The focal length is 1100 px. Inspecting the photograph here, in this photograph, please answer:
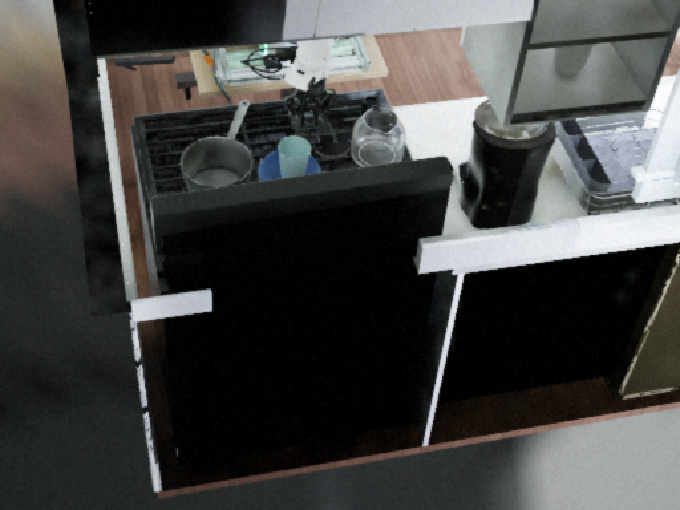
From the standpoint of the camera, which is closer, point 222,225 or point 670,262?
point 222,225

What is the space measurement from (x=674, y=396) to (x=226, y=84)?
6.064 ft

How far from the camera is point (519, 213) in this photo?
2.97m

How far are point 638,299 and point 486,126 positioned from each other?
2.721 feet

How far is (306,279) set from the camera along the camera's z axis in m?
2.92

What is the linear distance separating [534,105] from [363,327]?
0.89 metres

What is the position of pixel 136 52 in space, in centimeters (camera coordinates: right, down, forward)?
(-40.3, -40.0, 216.8)

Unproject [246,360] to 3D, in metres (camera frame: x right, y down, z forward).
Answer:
(-0.267, 0.301, 3.125)

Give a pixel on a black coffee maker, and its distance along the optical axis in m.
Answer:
(518, 164), 2.799 m

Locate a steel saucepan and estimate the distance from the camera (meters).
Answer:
[202, 156], 3.006 meters

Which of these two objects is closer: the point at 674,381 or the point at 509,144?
the point at 509,144

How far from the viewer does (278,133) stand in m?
3.23

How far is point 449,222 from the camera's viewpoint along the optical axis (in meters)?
3.00

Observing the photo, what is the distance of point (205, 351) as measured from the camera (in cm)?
304.6

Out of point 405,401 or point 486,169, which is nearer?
point 486,169

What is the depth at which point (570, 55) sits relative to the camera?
2.57 metres

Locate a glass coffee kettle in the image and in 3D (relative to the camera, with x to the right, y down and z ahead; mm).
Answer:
(371, 130), at (85, -338, 2984)

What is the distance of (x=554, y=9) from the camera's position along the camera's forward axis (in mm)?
2477

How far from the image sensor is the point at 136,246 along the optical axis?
4091 millimetres

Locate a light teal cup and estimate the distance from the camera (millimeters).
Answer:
[296,153], 2947 millimeters

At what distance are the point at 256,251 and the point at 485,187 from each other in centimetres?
62.4
